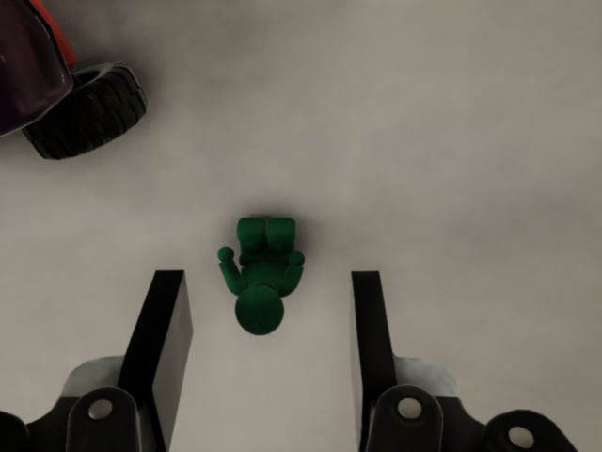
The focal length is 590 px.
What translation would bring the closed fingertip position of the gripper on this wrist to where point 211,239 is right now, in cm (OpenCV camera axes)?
(-1.8, -1.4, 2.1)

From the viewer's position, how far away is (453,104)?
147mm

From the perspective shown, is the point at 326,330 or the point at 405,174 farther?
the point at 326,330

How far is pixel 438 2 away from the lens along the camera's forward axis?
0.436 ft

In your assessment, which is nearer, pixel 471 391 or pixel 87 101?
pixel 87 101

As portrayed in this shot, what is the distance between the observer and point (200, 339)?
0.642 ft

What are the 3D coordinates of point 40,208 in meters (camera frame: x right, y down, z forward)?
(-0.073, -0.005, 0.166)

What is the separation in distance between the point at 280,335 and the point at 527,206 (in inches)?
3.41

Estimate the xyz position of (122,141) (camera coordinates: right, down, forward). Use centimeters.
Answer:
(-4.7, -2.2, 15.4)

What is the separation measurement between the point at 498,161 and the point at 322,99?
50 millimetres

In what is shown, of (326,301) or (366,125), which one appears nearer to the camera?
(366,125)

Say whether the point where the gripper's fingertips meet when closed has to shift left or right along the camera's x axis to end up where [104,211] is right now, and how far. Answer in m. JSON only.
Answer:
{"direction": "left", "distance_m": 0.047}

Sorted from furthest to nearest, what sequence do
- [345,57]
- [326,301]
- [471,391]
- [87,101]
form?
[471,391] > [326,301] > [345,57] > [87,101]

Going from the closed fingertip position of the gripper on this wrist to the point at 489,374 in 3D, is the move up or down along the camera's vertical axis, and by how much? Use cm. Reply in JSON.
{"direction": "down", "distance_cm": 3.4}

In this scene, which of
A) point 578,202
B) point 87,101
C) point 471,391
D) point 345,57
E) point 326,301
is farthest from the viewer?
point 471,391

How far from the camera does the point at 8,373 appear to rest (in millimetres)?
206

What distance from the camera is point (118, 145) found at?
0.507ft

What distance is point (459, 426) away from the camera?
4.30 inches

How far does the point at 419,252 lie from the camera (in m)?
0.17

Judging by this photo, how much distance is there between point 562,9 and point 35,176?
13.9 centimetres

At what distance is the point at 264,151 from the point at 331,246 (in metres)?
0.04

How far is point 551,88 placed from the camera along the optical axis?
0.14 m

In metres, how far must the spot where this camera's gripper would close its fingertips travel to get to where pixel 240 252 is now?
0.03

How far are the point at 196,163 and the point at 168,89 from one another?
21mm

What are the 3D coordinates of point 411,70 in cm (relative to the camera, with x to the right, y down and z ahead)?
(2.7, -3.8, 14.2)

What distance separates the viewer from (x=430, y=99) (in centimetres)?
14.6

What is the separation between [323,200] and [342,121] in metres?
0.02
